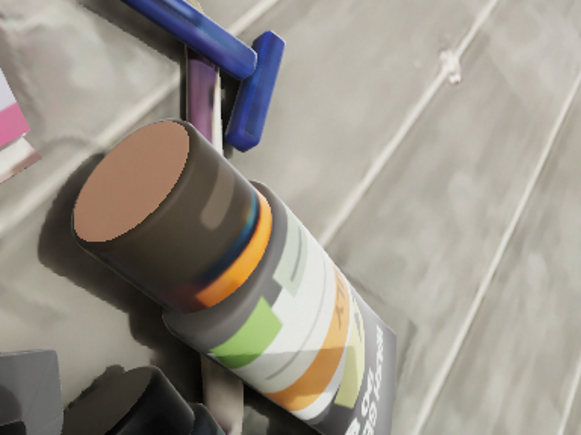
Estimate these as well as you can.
How far is the wash gel tube seen at column 304, row 333 away from the blue razor seen at column 235, row 56 in inches? Just the number. 3.2
please estimate depth for the wash gel tube seen at column 304, row 333
Answer in inches. Just the number. 6.4
Pixel column 139, row 408 — depth in inches? Just the number. 5.4
Tell me how far it is between pixel column 9, row 163 and pixel column 139, row 408. Answer in inches. Just the number. 2.5
What is the distance between pixel column 235, row 200 and pixel column 483, row 144, measured point to point in inches? Just the number. 7.0
Could you tell me how far apart pixel column 368, row 268 and pixel column 130, row 171 really are in inches? Just the number. 4.2
